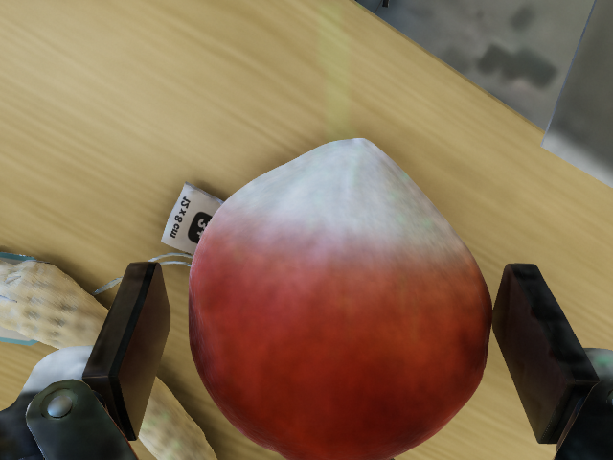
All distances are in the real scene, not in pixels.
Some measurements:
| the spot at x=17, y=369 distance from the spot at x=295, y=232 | 13.3 cm |
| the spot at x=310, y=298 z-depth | 10.8 cm |
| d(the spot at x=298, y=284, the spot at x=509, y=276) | 5.5 cm |
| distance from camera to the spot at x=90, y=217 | 17.0 cm |
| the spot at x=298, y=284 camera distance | 10.9 cm |
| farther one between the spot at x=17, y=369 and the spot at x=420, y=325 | the spot at x=17, y=369 |
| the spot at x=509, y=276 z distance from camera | 13.0 cm |
